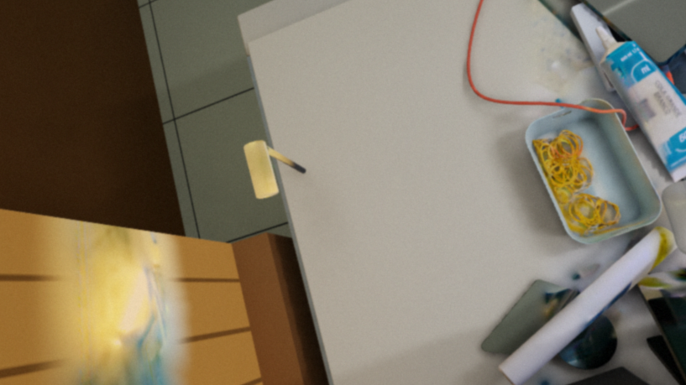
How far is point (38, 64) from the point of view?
118.5 centimetres

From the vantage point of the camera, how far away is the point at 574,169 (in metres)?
0.594

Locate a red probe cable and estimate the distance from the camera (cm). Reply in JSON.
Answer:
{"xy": [508, 102], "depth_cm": 60.4}

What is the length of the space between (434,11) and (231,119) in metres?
1.009

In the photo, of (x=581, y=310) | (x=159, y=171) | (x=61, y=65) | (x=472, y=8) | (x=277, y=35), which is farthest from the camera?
(x=159, y=171)

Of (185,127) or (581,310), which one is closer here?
(581,310)

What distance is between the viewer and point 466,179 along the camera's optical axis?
2.072 ft

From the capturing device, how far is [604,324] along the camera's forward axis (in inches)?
22.09

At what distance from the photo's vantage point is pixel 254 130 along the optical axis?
1561 mm

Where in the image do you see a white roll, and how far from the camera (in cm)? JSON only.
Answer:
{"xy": [657, 245], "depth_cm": 54.6}

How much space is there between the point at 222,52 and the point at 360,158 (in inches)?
43.04

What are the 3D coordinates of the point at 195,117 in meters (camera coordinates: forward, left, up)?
(1.618, 0.429, 0.219)

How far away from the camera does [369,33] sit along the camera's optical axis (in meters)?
0.688

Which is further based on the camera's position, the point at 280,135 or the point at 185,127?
the point at 185,127

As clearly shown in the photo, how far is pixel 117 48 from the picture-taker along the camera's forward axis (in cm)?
152.6

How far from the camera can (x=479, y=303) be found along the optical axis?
60.8 cm

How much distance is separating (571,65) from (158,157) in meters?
1.208

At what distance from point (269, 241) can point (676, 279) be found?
0.431 meters

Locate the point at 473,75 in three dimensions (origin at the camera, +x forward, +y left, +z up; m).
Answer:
(0.647, -0.147, 0.132)
